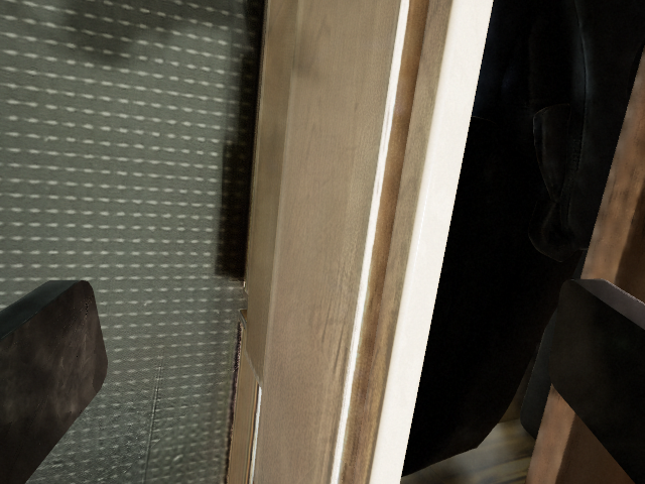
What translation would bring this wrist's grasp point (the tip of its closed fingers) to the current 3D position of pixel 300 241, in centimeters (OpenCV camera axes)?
(-1.7, -1.2, 24.6)

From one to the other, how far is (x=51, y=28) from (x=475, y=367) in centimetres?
80.2

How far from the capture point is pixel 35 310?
0.224 feet

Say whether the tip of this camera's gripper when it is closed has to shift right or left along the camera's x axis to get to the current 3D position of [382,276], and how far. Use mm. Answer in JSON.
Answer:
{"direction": "right", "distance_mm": 32}

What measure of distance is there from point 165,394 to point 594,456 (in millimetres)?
888

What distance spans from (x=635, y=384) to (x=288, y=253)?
0.313 m

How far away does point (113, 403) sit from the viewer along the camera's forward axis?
3.097 feet

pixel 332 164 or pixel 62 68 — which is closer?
pixel 332 164

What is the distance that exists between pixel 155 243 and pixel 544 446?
0.775 m

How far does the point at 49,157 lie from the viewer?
781mm

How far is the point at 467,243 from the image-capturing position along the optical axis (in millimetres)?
370

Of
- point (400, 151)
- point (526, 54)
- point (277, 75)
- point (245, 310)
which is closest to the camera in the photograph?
point (400, 151)

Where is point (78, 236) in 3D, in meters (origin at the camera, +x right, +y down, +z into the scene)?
(-0.447, -0.010, 0.831)

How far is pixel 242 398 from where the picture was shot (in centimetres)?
96.2

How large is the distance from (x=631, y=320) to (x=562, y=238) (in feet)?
1.036

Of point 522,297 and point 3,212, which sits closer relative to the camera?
point 522,297

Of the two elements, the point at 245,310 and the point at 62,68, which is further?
the point at 245,310

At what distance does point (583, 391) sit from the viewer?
7.6 centimetres

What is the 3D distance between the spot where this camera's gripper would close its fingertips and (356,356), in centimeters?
18.2

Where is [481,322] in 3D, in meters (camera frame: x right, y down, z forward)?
(0.135, 0.068, 0.386)

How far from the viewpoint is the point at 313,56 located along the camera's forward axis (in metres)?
0.322

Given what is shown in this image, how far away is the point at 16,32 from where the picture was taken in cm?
71.7

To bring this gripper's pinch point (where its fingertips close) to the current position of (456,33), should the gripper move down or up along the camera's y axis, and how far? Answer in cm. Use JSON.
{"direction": "up", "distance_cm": 9.8}

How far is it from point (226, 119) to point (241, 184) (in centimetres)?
12.9

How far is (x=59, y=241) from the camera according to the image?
0.822 metres

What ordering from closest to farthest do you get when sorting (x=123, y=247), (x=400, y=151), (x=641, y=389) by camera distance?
1. (x=641, y=389)
2. (x=400, y=151)
3. (x=123, y=247)

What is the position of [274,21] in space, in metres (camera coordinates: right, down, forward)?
(-0.059, -0.273, 0.564)
